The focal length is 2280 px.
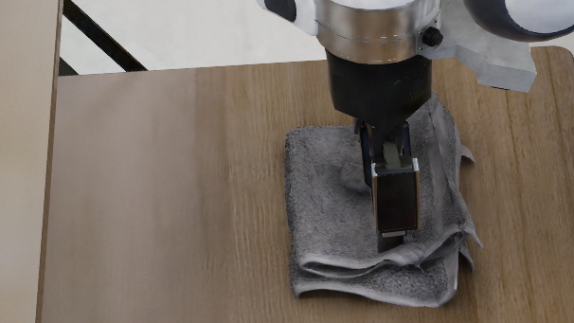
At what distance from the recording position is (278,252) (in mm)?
1677

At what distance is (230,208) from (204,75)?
0.17m

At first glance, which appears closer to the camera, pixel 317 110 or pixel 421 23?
pixel 421 23

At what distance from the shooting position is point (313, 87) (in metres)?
1.83

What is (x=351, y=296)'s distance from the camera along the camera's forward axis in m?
1.64

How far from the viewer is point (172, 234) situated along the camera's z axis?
1.70 m

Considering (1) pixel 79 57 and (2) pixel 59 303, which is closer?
(2) pixel 59 303

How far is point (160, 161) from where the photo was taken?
69.48 inches

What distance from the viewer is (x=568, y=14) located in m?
1.42

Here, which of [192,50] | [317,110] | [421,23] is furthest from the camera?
[192,50]

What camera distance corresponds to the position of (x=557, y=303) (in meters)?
1.62

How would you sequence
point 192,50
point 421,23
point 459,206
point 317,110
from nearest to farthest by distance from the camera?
point 421,23
point 459,206
point 317,110
point 192,50

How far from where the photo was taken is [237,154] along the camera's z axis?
5.795 ft

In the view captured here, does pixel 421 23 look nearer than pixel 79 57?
Yes

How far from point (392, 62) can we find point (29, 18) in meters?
0.30

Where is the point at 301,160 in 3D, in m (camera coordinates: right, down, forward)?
(0.011, -0.001, 1.722)

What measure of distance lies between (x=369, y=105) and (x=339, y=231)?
0.14m

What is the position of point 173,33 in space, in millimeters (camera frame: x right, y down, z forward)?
(-153, -173, 3087)

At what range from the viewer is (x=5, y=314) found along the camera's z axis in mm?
1452

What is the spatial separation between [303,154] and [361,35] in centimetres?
22.4

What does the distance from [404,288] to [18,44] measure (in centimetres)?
33.5

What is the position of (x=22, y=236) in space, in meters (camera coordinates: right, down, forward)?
(-0.175, 0.049, 1.509)

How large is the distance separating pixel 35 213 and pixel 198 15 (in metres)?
1.61
